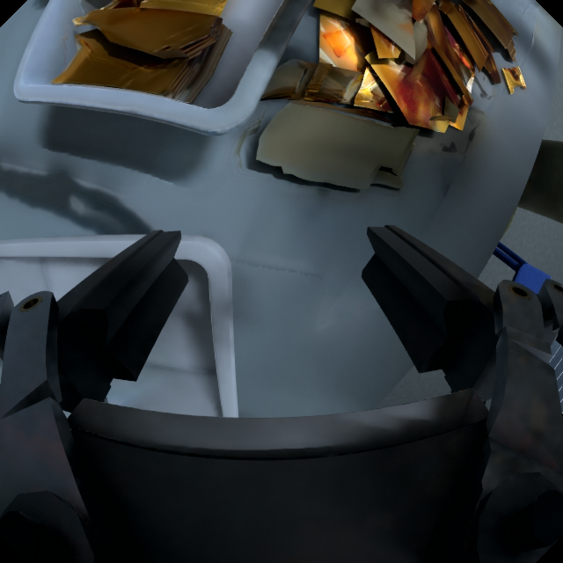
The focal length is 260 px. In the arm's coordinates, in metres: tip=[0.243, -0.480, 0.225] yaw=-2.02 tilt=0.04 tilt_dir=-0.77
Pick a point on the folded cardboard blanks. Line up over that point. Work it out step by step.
Folded cardboard blanks: at (140, 32)
Spot straight below the gripper: (271, 197)
Offset right in the picture ≈ -0.098 m
Offset up in the picture ≈ 0.156 m
Picture right, in the arm's axes = (cos(yaw), sin(yaw)) = (cos(-2.02), sin(-2.02)) = (-0.434, -0.901)
Picture up, in the arm's axes = (-sin(yaw), cos(yaw)) = (0.901, -0.434)
Move = offset right × picture right + offset up × picture up = -0.098 × (-0.434, -0.901) + 0.156 × (0.901, -0.434) = (0.183, 0.021) m
Goal = tip + move = (0.243, -0.480) + (0.183, 0.021) = (0.426, -0.459) m
Distance to move = √(0.183² + 0.021²) = 0.184 m
Lined up already (within 0.02 m)? 0.184 ≥ 0.02, so no
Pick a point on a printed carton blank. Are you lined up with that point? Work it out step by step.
Printed carton blank: at (425, 100)
Spot straight below the gripper: (271, 197)
Offset right in the picture ≈ 0.155 m
Offset up in the picture ≈ 0.112 m
Picture right, in the arm's axes = (cos(yaw), sin(yaw)) = (cos(-2.02), sin(-2.02)) = (-0.434, -0.901)
Picture up, in the arm's axes = (-sin(yaw), cos(yaw)) = (0.901, -0.434)
Move = offset right × picture right + offset up × picture up = 0.155 × (-0.434, -0.901) + 0.112 × (0.901, -0.434) = (0.034, -0.188) m
Goal = tip + move = (0.243, -0.480) + (0.034, -0.188) = (0.277, -0.668) m
Distance to move = √(0.034² + (-0.188)²) = 0.191 m
Lined up (within 0.02 m)? 0.191 ≥ 0.02, so no
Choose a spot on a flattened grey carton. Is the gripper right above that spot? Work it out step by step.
Flattened grey carton: at (298, 149)
Spot straight below the gripper: (271, 197)
Offset right in the picture ≈ 0.024 m
Offset up in the picture ≈ 0.046 m
Picture right, in the arm's axes = (cos(yaw), sin(yaw)) = (cos(-2.02), sin(-2.02)) = (-0.434, -0.901)
Picture up, in the arm's axes = (-sin(yaw), cos(yaw)) = (0.901, -0.434)
Move = offset right × picture right + offset up × picture up = 0.024 × (-0.434, -0.901) + 0.046 × (0.901, -0.434) = (0.031, -0.042) m
Goal = tip + move = (0.243, -0.480) + (0.031, -0.042) = (0.274, -0.522) m
Distance to move = √(0.031² + (-0.042)²) = 0.052 m
Lined up (within 0.02 m)? 0.052 ≥ 0.02, so no
